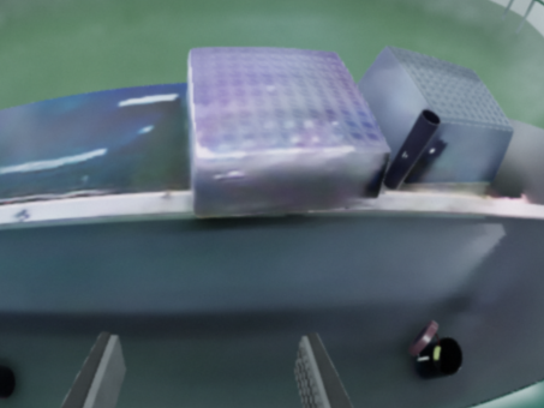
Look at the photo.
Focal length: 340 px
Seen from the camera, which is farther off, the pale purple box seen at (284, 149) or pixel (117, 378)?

pale purple box seen at (284, 149)

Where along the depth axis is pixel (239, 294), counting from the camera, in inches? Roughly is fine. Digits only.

21

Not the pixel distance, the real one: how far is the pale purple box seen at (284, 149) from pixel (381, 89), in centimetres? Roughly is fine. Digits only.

40

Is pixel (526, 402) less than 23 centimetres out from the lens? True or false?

False.

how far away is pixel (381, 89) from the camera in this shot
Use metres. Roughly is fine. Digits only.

0.77

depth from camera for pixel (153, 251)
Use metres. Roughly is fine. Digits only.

0.54

